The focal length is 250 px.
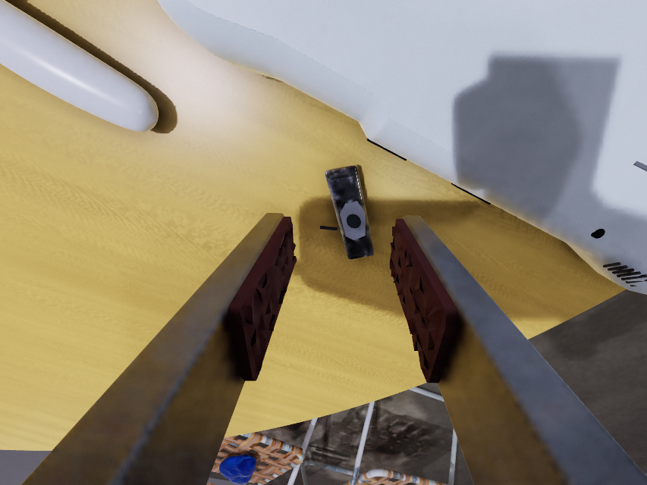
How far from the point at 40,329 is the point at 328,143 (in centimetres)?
17.5

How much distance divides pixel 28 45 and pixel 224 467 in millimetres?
1342

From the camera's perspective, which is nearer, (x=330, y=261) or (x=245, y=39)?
(x=245, y=39)

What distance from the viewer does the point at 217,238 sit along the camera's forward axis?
4.27 inches

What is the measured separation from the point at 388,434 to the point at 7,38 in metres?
1.953

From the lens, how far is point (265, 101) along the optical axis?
0.274 feet

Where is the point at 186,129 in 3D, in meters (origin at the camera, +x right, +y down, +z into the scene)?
(-0.046, -0.039, 0.090)

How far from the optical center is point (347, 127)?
8.4 cm

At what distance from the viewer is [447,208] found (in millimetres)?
93

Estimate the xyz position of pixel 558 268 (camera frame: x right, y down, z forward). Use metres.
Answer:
(0.105, 0.011, 0.100)

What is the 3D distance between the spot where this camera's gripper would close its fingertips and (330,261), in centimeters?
3.5

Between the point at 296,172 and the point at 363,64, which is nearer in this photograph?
the point at 363,64

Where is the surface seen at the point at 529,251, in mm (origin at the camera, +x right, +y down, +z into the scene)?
(89, 4, 98)

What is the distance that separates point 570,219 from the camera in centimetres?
6.4

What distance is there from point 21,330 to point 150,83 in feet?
0.491

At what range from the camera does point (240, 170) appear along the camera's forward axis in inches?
3.72

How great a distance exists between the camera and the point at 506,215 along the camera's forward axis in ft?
0.302

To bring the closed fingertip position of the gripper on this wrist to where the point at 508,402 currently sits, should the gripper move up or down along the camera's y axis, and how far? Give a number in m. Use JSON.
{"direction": "down", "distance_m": 0.017}

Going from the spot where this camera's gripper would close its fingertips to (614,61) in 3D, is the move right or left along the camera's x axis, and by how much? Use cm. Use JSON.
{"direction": "right", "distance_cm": 5.7}

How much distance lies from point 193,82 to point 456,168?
8.5 cm

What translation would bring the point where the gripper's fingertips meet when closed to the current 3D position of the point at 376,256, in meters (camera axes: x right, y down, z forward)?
(0.017, 0.006, 0.030)

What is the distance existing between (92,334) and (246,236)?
0.456ft

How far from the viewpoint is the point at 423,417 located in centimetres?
140.2

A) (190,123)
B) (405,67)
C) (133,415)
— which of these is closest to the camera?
(133,415)

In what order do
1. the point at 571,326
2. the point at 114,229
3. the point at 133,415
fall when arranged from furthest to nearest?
the point at 571,326, the point at 114,229, the point at 133,415

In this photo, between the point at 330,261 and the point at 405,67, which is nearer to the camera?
the point at 405,67

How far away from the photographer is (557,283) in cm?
10.3
